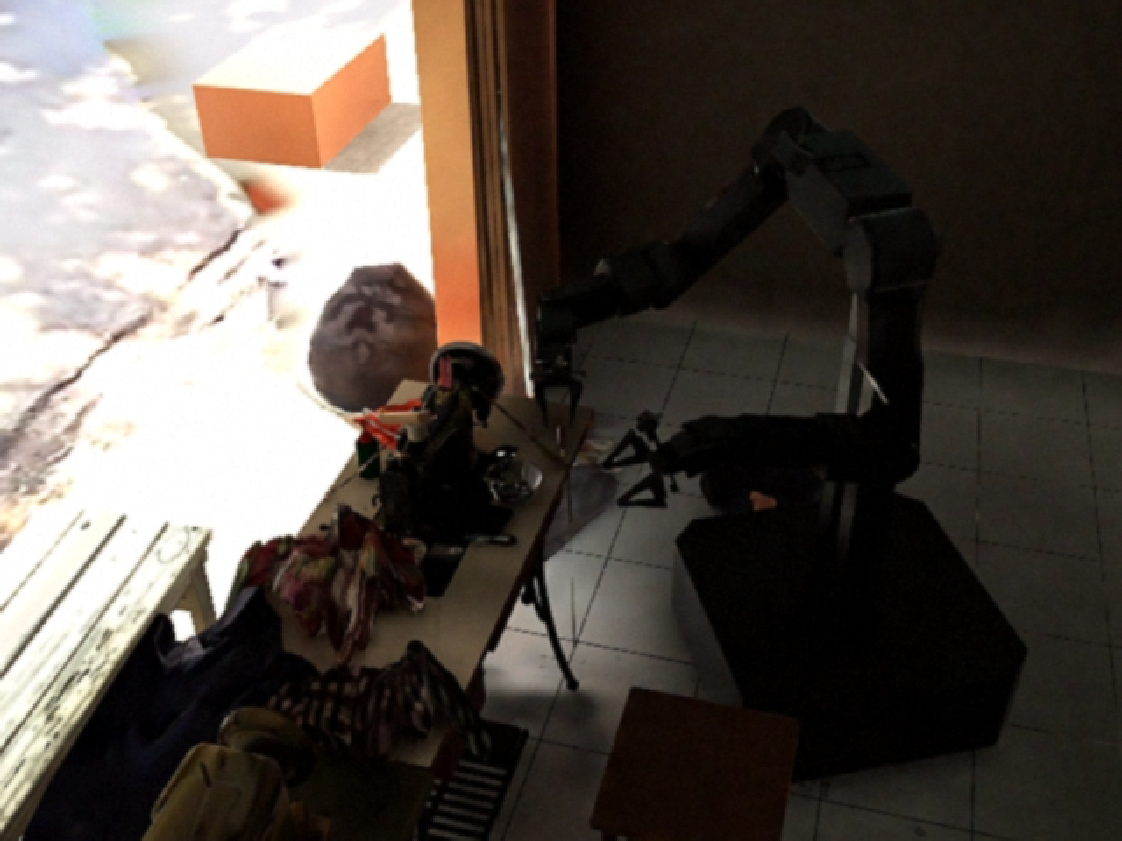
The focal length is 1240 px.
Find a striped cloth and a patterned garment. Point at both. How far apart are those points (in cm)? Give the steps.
Striped cloth: at (347, 706), depth ≈ 167.8 cm
Patterned garment: at (328, 580), depth ≈ 184.1 cm
Offset across the image ≈ 16.1 cm
Depth offset = 184.1 − 167.8 = 16.3 cm
Distance = √(offset across the image² + depth offset²) = √(16.1² + 16.3²) = 22.9 cm
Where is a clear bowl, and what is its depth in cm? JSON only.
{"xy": [514, 465], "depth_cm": 218.0}
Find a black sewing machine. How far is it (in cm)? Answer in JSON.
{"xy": [418, 491], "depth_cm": 196.7}
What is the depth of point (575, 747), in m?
2.64
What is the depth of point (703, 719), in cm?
212.2
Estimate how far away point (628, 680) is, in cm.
279.3
